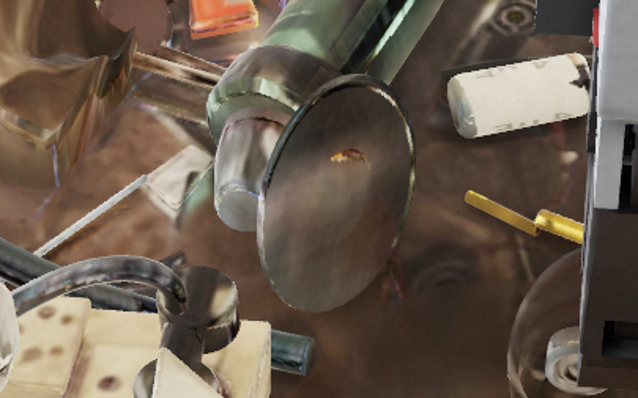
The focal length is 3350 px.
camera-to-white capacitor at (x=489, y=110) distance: 1.48 m.
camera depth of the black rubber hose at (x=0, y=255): 1.43 m.
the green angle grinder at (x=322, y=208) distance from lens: 1.39 m.
